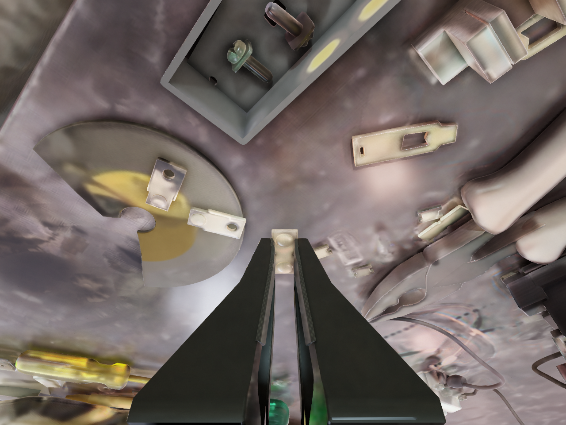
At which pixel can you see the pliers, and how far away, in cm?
(445, 272), 17.1 cm

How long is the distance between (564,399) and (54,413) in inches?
15.75

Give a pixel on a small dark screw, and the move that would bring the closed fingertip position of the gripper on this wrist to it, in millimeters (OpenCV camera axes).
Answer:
(297,36), offset (4, -68, -31)

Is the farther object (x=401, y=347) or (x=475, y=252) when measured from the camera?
(x=401, y=347)

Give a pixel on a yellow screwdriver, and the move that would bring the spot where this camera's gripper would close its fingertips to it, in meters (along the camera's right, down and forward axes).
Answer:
(77, 365), offset (-0.144, 0.092, 0.108)

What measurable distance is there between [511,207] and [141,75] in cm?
15.2

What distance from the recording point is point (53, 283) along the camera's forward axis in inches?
8.01

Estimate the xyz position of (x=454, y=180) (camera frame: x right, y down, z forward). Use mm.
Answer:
(74, -14, 153)

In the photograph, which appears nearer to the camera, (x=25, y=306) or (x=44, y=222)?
(x=44, y=222)

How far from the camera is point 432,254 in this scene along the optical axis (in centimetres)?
16.6

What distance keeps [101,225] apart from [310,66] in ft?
0.421

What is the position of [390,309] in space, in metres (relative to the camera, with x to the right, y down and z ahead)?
(0.060, 0.053, 0.196)

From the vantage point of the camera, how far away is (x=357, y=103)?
0.431 ft

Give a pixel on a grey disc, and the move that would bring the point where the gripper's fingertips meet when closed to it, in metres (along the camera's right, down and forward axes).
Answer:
(189,255), offset (-0.049, 0.008, 0.044)

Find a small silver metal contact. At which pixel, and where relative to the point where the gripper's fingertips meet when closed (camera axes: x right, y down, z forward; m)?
(214, 217), offset (-0.032, -0.012, 0.024)

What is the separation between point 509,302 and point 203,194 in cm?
18.5

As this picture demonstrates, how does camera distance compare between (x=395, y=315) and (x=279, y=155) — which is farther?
(x=395, y=315)

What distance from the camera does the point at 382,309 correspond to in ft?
0.630

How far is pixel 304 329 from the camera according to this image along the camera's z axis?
0.298 ft

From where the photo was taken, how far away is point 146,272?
0.191 metres

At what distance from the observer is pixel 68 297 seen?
212 millimetres

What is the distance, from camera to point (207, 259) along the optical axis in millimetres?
184
